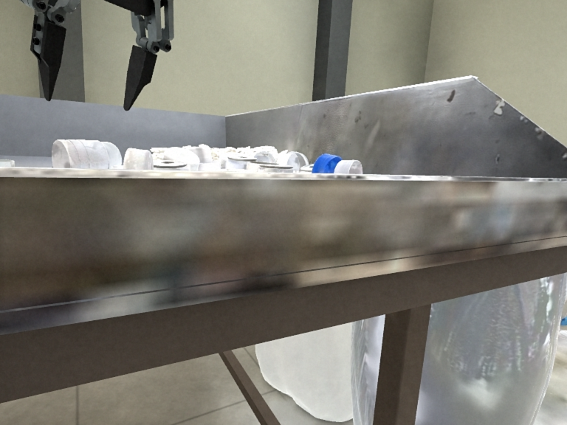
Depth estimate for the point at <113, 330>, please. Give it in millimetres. 153 mm
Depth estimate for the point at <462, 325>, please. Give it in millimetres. 565 mm
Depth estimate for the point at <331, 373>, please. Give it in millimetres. 1022 mm
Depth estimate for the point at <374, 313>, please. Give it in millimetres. 229 mm
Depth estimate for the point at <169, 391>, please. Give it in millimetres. 1188 mm
